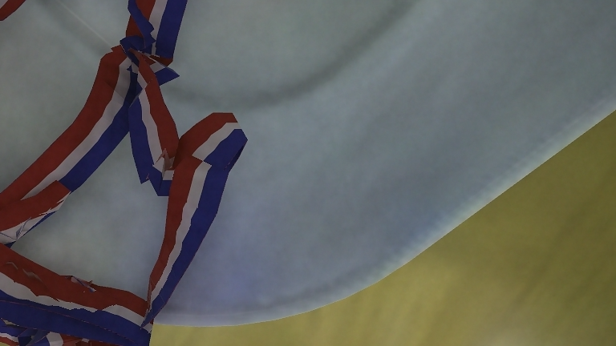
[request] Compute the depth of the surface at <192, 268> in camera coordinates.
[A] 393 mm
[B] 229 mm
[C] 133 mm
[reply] C
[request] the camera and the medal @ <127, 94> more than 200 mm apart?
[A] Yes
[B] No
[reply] B
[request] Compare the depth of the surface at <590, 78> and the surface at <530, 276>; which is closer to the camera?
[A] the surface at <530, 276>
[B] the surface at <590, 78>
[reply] B
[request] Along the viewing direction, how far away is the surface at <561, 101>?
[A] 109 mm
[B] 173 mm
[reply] A
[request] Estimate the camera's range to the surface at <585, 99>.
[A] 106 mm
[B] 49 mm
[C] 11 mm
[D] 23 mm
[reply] A
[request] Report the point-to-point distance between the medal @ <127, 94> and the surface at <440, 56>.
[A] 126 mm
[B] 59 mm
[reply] B
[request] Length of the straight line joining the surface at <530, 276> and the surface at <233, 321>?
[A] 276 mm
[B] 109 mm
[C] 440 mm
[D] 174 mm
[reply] B
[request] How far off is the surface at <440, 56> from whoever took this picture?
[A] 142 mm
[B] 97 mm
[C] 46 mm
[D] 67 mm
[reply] A
